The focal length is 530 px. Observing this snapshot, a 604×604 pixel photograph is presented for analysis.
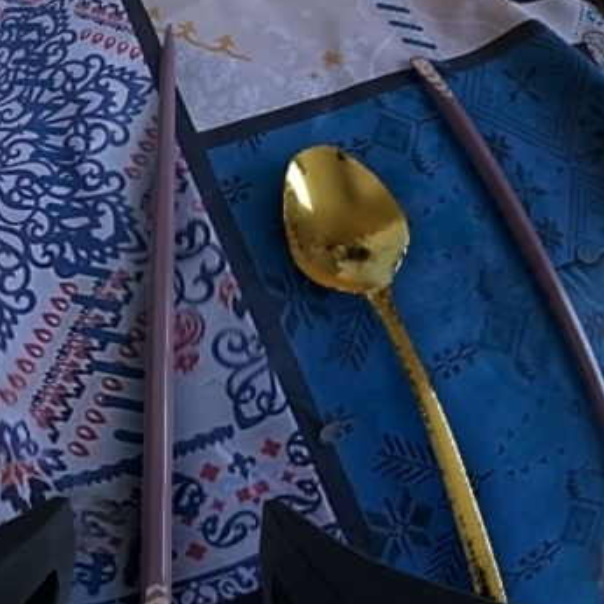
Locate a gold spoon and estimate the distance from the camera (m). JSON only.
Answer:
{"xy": [349, 237], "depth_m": 0.163}

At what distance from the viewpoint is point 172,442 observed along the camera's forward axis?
5.34 inches

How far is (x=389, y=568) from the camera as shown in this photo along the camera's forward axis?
0.189 feet

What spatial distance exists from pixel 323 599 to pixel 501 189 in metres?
0.153

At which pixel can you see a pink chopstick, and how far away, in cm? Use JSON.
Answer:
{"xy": [165, 209], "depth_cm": 14.7}

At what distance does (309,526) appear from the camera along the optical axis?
7.6cm

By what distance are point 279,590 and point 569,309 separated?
0.134 m

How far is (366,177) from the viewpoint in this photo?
0.526 feet

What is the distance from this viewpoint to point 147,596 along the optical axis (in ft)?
0.400

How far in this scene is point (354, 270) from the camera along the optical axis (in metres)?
0.158

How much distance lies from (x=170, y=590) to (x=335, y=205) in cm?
12.2

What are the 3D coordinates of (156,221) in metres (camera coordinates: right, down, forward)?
(-0.042, -0.023, 0.146)

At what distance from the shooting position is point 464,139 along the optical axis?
0.179 m

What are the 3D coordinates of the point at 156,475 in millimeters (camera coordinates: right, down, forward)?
(-35, 46, 129)

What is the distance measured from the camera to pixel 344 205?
163mm
